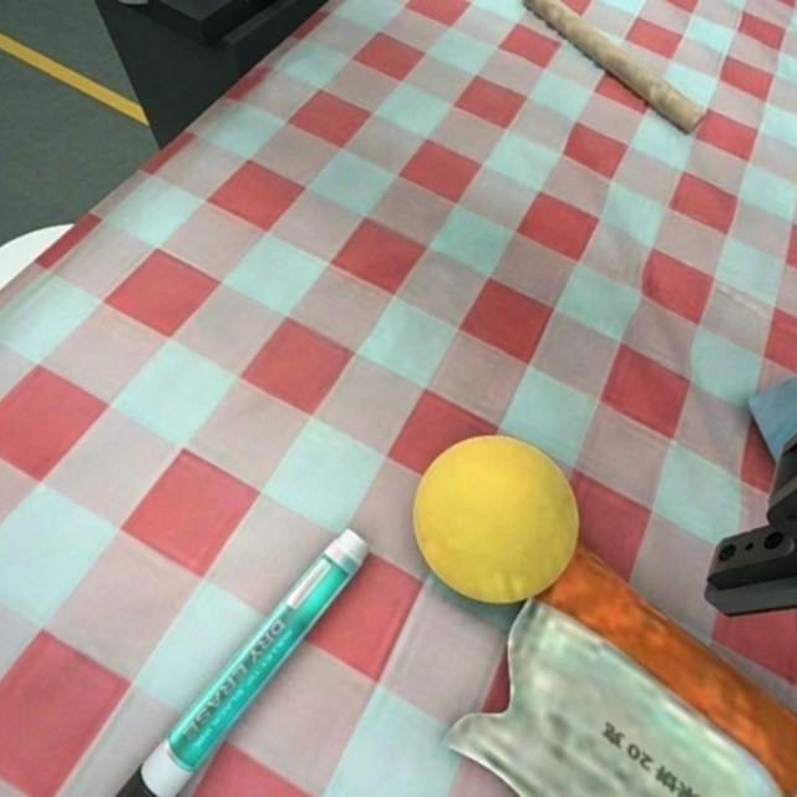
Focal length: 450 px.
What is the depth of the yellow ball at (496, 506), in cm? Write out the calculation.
True span ≈ 5.8 cm
Opposite edges: (496, 435), (496, 602)
Span in pixels = 602 - 435 = 167 px
Distance from the camera = focal length × true span / span in pixels = 450 × 5.8 / 167 = 15.6 cm
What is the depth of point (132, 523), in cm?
18.7
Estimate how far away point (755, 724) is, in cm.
16.3
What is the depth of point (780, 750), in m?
0.165
